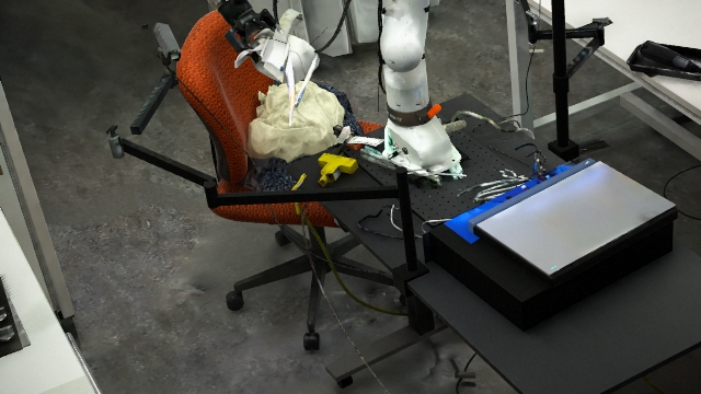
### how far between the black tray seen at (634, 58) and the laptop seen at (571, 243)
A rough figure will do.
3 feet

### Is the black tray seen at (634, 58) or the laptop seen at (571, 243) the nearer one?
the laptop

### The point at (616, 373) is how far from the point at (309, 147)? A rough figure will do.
5 feet

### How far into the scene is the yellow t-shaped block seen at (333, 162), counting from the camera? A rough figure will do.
12 feet

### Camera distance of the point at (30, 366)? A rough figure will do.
10 feet

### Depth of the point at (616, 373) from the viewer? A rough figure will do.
10 feet

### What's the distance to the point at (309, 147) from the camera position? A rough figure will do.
13 feet

